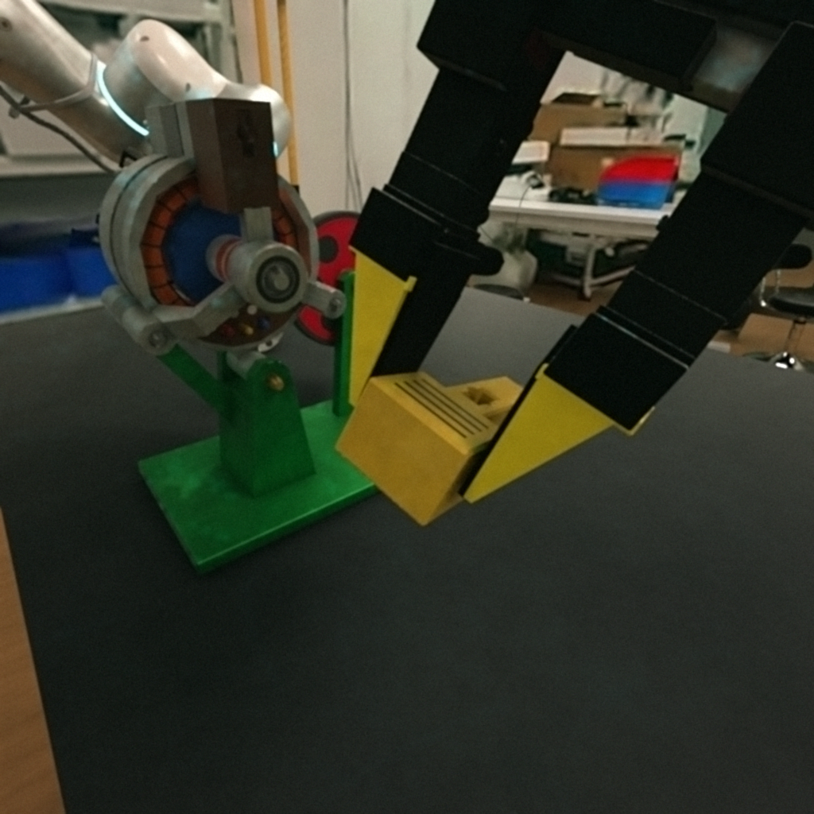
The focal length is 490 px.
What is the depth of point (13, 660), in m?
1.066
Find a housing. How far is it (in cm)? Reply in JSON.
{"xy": [230, 170], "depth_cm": 20.2}
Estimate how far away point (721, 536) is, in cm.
31.8
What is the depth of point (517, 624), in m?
0.257
